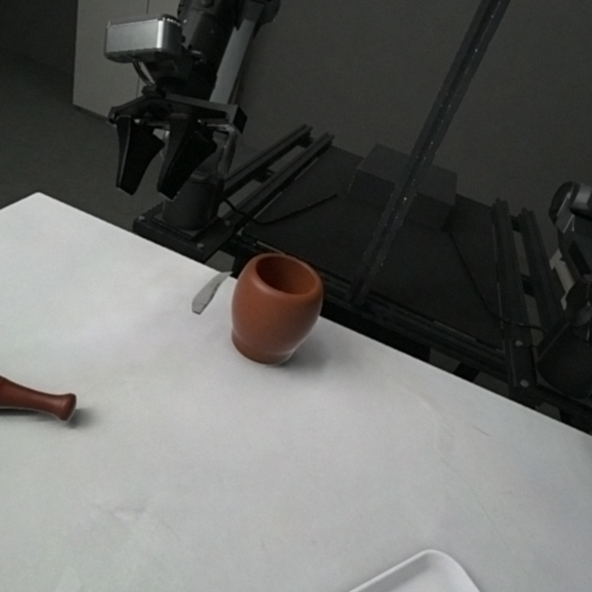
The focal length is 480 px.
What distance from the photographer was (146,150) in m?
0.464

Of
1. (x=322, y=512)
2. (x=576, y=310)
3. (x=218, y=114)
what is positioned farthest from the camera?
(x=576, y=310)

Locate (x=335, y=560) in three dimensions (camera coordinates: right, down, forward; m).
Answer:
(0.031, 0.219, 0.425)

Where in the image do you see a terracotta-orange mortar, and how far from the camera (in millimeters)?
[262,330], 524 millimeters

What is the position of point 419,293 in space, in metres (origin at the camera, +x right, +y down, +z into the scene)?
(0.215, -0.007, 0.869)

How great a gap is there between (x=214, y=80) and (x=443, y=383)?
1.532 ft

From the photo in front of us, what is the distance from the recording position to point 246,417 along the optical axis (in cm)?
50.6

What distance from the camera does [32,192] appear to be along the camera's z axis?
2.003m

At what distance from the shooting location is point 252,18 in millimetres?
681

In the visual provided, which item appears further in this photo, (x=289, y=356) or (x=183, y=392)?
(x=289, y=356)

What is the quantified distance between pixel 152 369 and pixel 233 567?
20.8 cm

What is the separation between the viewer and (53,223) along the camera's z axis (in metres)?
0.654

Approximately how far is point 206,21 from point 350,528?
49.4 cm

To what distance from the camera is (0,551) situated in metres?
0.344

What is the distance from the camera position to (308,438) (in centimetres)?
51.2

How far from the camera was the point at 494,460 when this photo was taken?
57.5 cm

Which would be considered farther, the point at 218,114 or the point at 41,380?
the point at 41,380

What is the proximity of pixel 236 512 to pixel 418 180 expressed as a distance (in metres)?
0.472
